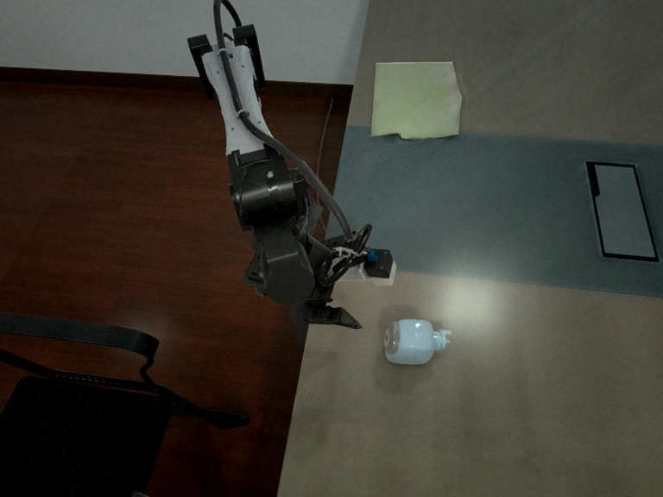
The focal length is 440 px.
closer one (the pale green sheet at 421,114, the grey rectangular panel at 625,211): The grey rectangular panel.
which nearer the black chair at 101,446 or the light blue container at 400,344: The light blue container.
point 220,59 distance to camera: 56.9 cm.
